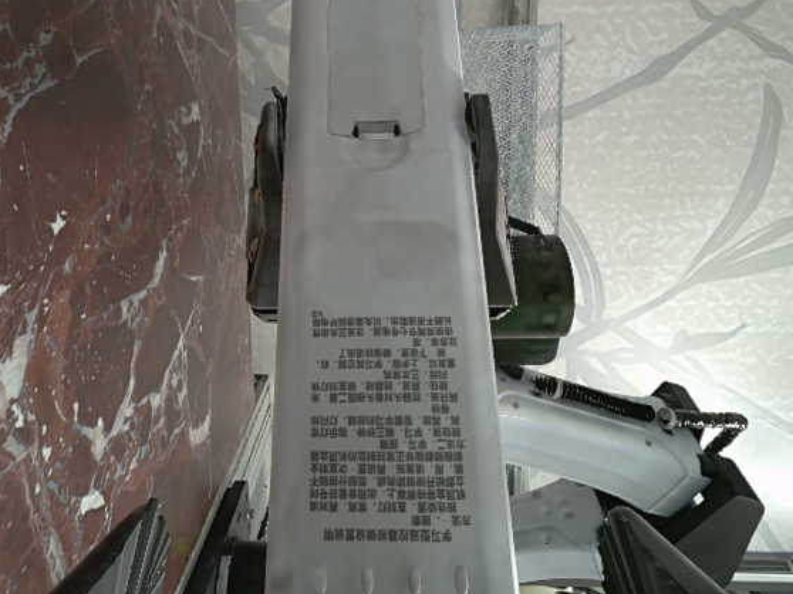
Lining up with the spot at (479,161) — what's the left/right and up/down move for the gripper? Roughly is fine. Reply in plain English. Answer: 1 inch right and 2 inches up.
What's the move from fingertips to the white remote control, per gripper axis? Roughly is fine. Reply in plain English. Answer: About 0 inches left, 1 inch up and 2 inches forward.
Figure out the distance from the fingertips to the spot at (108,213). Roughly is fine. Reply in plain English. Answer: Close to 11 inches.
Need depth of the spot at (479,161) from the camera. Roughly is fine. Reply in plain English. Answer: 5 inches, roughly.
